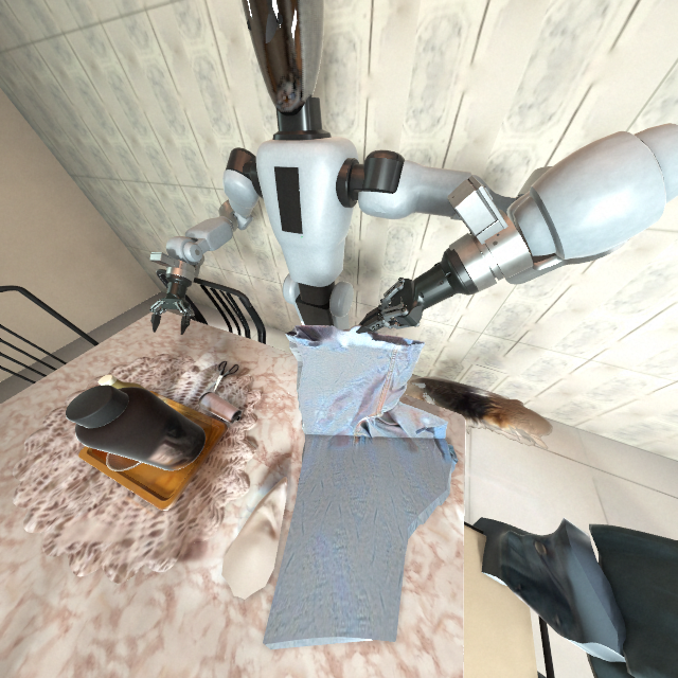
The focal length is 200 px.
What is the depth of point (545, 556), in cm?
45.6
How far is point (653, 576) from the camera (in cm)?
33.8
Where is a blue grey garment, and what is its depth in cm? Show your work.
Location: (345, 478)
Edges: (297, 485), (447, 496)
Apparent size = sqrt((447 - 297)^2 + (496 - 485)^2) = 150 px
Physical size: about 35.8 cm
Distance = focal length * physical size / apparent size = 200 * 35.8 / 150 = 47.7 cm
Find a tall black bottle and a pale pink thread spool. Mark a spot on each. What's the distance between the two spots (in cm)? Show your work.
Tall black bottle: at (172, 432), depth: about 44.5 cm
Pale pink thread spool: at (208, 400), depth: about 60.4 cm
Difference across the image: about 3.2 cm
Depth difference = 60.4 - 44.5 = 15.9 cm
Distance = sqrt(difference across the image^2 + depth difference^2) = sqrt(3.2^2 + 15.9^2) = 16.2 cm
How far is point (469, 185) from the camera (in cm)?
19.9
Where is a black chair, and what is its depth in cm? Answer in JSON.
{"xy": [22, 290], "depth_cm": 85.1}
